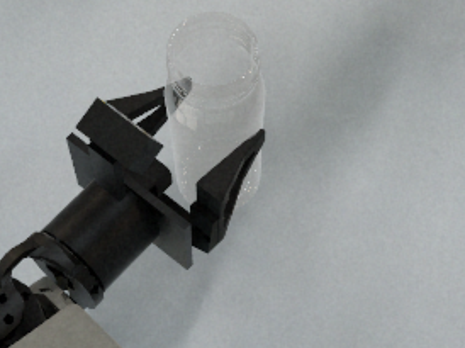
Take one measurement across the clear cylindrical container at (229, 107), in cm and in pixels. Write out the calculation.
Actual span ≈ 6.4 cm
Endpoints: (166, 107), (264, 107)
Span in pixels = 264 - 166 = 98 px
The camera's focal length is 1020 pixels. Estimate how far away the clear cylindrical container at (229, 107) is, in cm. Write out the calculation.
Depth = focal length × actual span / span in pixels = 1020 × 6.4 / 98 = 66.6 cm
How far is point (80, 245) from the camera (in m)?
0.638
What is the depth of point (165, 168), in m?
0.659
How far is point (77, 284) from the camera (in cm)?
64.3
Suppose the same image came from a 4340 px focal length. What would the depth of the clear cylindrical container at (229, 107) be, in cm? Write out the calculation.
Depth = focal length × actual span / span in pixels = 4340 × 6.4 / 98 = 283.4 cm
